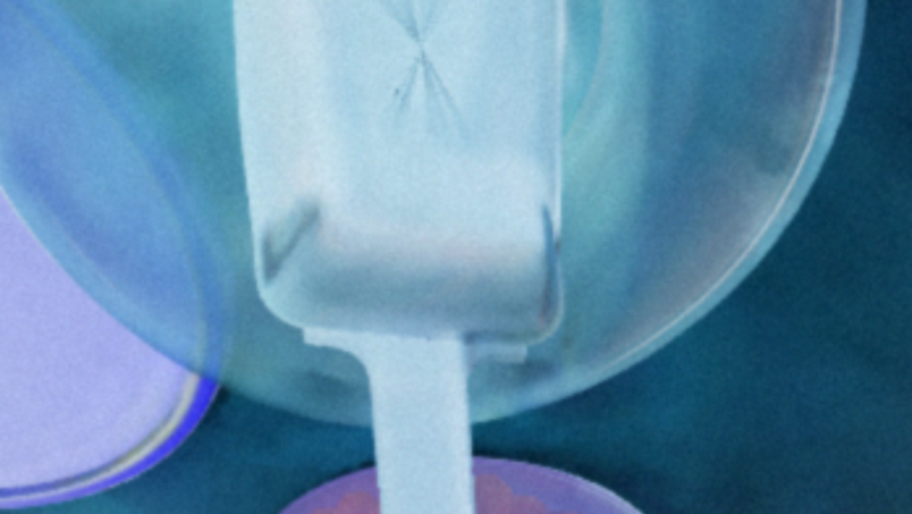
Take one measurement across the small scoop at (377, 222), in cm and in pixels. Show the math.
Actual span ≈ 5.5 cm
Endpoints: (252, 222), (560, 222)
Span in the image = 560 - 252 = 308 px
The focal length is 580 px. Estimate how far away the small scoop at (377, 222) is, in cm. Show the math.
Distance from the camera = focal length * actual span / span in the image = 580 * 5.5 / 308 = 10.4 cm
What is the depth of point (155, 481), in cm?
20.6
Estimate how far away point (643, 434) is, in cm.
19.4
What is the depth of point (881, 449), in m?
0.198
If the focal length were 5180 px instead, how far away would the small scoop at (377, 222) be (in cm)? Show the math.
Distance from the camera = focal length * actual span / span in the image = 5180 * 5.5 / 308 = 92.5 cm
